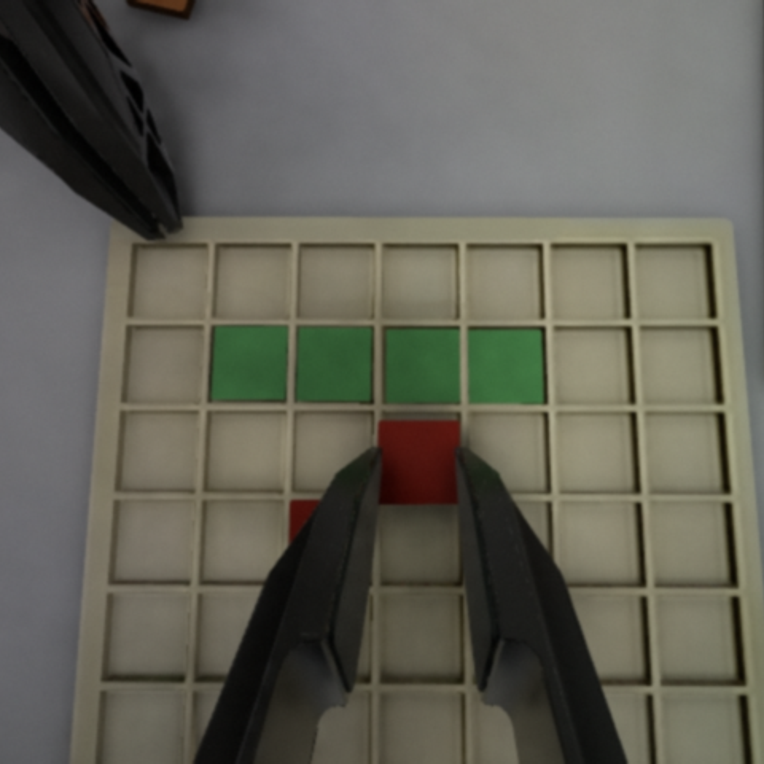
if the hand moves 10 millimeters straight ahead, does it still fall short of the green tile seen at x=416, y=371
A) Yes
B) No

A

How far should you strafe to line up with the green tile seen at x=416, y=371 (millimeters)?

Left by 1 millimeter

